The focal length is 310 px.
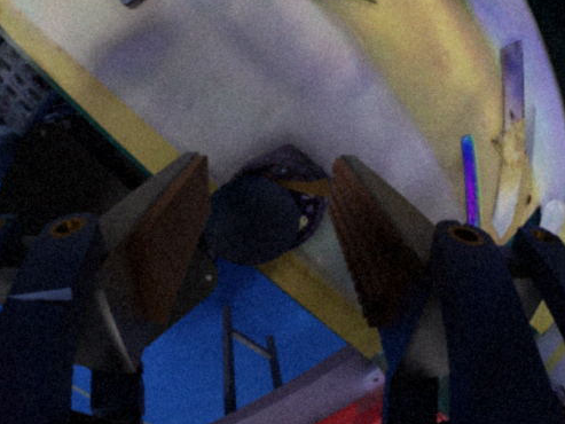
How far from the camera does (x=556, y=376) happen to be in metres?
0.217

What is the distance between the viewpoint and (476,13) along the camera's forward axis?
0.390ft

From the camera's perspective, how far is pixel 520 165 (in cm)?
15.8

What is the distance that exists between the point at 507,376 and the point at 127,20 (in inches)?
5.90

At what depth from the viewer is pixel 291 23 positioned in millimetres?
114

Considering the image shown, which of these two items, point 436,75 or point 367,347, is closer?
point 436,75

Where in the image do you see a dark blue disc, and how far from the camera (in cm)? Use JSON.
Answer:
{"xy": [264, 211], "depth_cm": 13.2}

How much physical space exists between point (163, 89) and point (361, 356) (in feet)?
1.343

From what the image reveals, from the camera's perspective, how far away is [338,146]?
0.140 meters

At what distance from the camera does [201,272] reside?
58.2cm

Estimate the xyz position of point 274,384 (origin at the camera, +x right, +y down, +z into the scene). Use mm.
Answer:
(-25, 603, 972)

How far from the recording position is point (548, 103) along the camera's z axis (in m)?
0.146

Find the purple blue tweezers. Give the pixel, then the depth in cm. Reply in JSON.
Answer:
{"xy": [475, 186], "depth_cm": 15.7}

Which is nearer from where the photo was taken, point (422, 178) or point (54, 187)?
point (422, 178)

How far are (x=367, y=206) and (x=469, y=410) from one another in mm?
50

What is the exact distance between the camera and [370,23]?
11.8cm

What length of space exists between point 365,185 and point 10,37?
170 millimetres

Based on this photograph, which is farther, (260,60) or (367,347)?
(367,347)

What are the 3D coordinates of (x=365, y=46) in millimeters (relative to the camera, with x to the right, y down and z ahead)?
(37, -74, 122)
